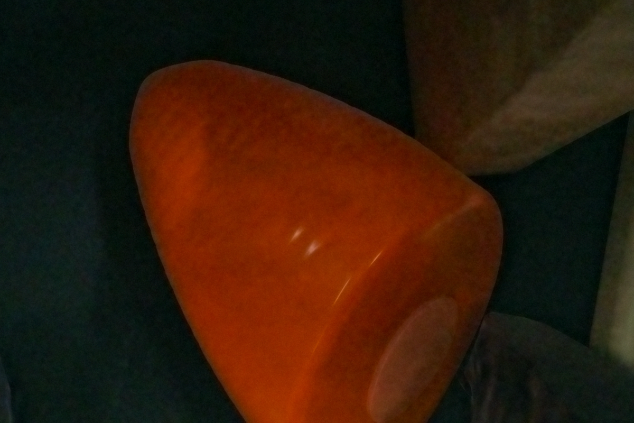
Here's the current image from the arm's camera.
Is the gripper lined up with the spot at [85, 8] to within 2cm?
no
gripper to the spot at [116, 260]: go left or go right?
left
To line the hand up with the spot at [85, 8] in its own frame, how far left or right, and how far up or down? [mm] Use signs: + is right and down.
(-22, -35)
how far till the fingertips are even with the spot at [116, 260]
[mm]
9
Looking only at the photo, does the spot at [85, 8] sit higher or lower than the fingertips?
higher
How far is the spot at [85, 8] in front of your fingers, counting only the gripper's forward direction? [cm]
2.6
